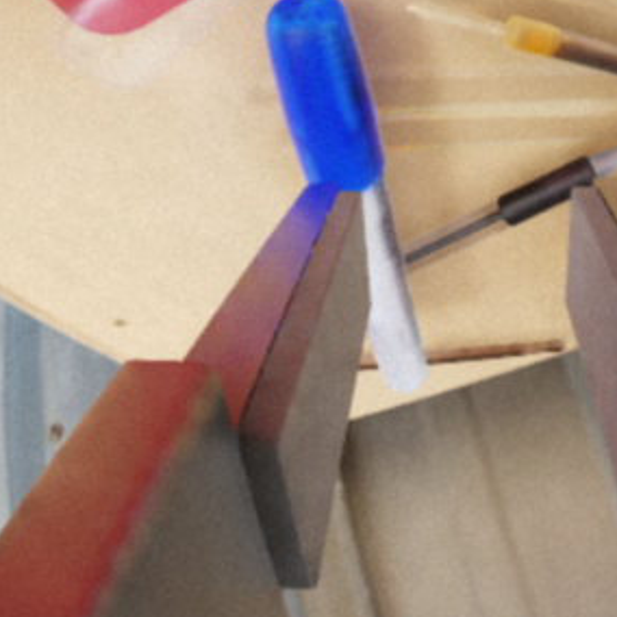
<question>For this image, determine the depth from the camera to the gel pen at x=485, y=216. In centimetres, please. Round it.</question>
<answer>16 cm</answer>
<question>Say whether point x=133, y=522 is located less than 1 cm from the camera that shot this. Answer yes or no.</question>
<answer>no</answer>
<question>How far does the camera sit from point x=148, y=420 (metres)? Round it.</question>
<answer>0.04 m</answer>
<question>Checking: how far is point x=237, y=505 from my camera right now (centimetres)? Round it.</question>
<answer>4 cm</answer>
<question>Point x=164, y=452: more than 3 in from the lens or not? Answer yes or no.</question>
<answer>no</answer>
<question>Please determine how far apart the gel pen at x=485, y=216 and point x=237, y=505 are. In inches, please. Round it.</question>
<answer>5 in</answer>
